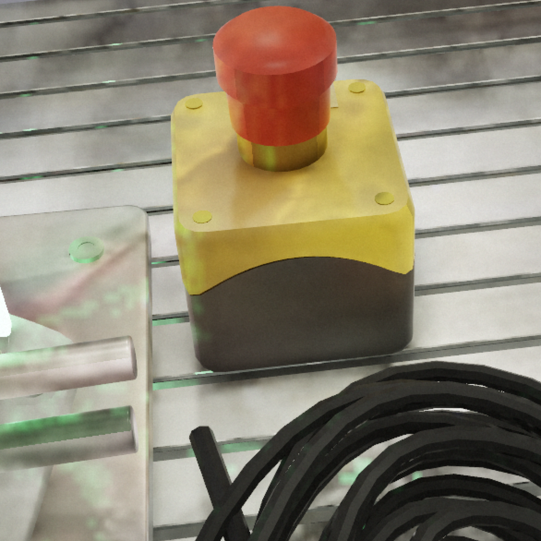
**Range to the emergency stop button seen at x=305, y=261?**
38.3cm

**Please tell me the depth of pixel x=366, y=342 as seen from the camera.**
41.1cm

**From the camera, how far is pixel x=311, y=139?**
39.0cm

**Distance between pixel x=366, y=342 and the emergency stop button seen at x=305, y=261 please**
4.3cm

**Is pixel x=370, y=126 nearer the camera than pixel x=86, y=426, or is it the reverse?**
Pixel x=86, y=426

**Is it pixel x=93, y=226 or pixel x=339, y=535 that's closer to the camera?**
Pixel x=339, y=535

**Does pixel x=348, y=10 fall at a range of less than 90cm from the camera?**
Yes

